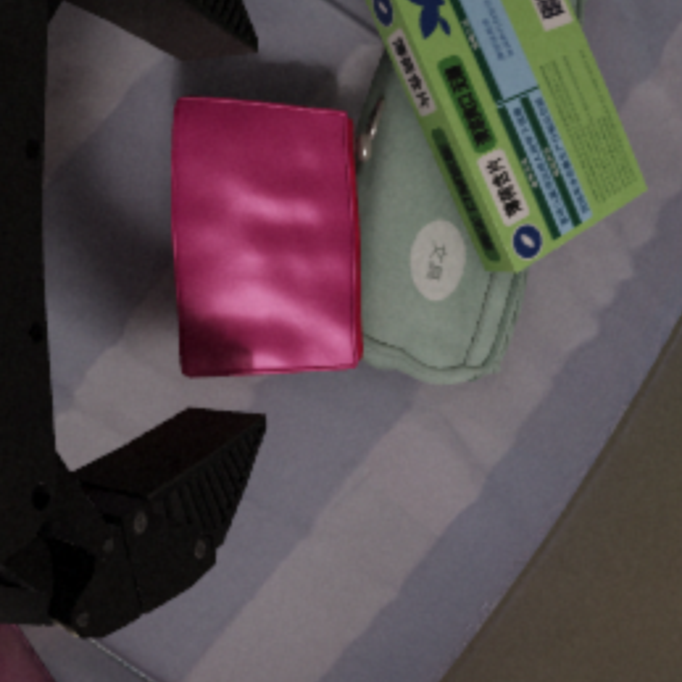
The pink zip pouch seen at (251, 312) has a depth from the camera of 0.218 meters.
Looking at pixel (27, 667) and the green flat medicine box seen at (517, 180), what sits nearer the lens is the green flat medicine box seen at (517, 180).
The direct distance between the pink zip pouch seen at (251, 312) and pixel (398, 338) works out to 0.058 meters.
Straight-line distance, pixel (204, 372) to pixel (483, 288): 0.113 meters.
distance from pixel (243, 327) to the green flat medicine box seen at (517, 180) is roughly 0.112 meters
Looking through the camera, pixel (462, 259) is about 0.242 meters away.
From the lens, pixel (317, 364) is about 0.225 meters away.
